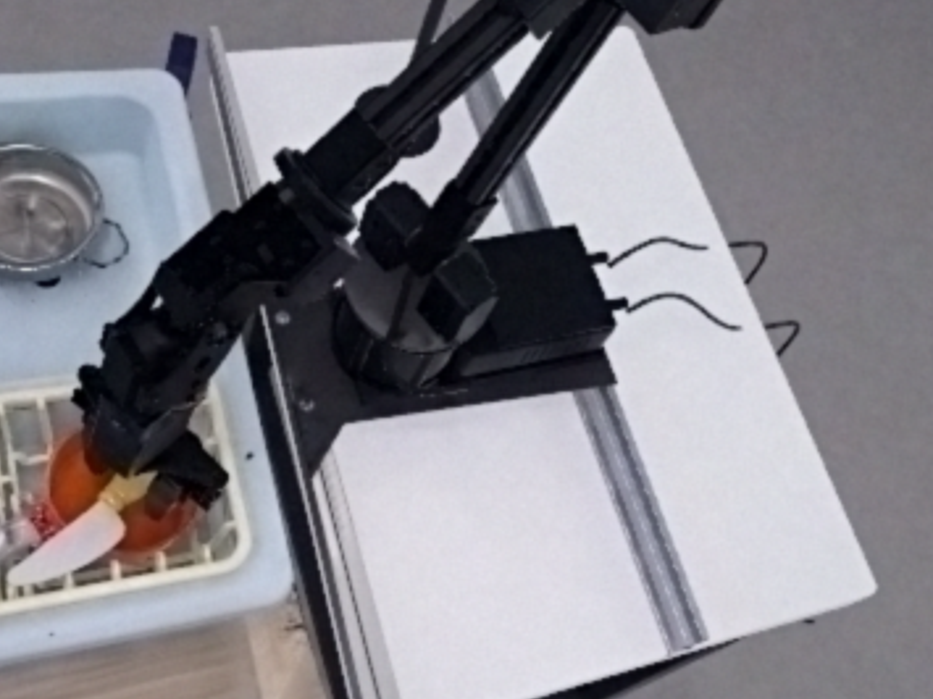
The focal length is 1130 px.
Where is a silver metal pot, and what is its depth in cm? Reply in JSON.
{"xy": [38, 227], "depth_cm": 78.3}
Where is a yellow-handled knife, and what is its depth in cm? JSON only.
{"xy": [93, 537], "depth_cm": 65.0}
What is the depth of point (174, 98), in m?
0.79
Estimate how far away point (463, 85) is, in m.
0.52
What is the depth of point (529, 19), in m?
0.49
